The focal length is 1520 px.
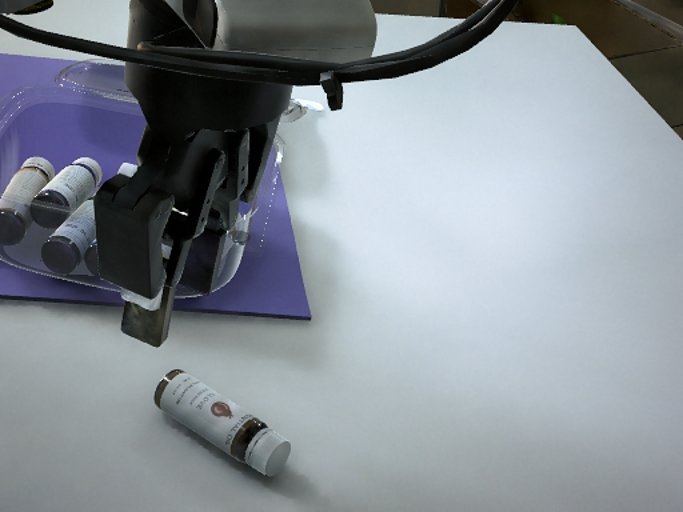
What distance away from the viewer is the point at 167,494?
0.761 meters

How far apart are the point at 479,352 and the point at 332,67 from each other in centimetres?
42.1

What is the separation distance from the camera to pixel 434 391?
0.877 m

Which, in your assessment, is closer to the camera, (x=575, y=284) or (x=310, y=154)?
(x=575, y=284)

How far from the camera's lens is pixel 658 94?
2535mm

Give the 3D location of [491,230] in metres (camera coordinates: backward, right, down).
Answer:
(-1.053, 0.104, -0.018)

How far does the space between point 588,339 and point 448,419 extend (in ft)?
0.467

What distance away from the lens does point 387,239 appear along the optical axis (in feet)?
3.333

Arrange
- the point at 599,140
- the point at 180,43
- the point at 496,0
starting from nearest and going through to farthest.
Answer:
the point at 496,0
the point at 180,43
the point at 599,140

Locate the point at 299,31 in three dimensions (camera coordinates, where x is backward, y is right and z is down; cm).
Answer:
(-56.6, -1.6, -8.4)

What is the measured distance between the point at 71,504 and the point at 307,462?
129mm

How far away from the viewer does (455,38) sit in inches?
20.01

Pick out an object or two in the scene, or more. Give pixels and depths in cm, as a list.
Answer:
- small bottle (184,400): 79.5 cm

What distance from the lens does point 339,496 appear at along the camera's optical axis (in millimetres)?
783

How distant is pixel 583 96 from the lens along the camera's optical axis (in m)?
1.278

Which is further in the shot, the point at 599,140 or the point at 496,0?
the point at 599,140

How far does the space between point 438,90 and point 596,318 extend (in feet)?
1.060

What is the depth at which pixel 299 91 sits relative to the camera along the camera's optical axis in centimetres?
118.7
